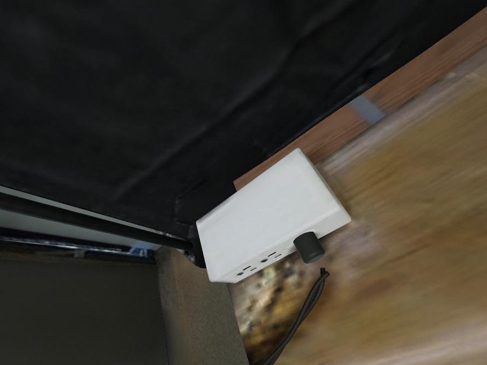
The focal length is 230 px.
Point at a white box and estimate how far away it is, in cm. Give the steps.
Position in the image: (231, 233)
Endpoints: (206, 267), (326, 182)
Size in pixels = √((326 - 206)² + (267 - 182)²) = 147 px
True size ≈ 13.8 cm
Distance from the camera = focal length · true size / size in pixels = 230 · 13.8 / 147 = 21.6 cm
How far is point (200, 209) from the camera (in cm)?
43.5
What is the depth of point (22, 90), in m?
0.202
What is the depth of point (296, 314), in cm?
20.8
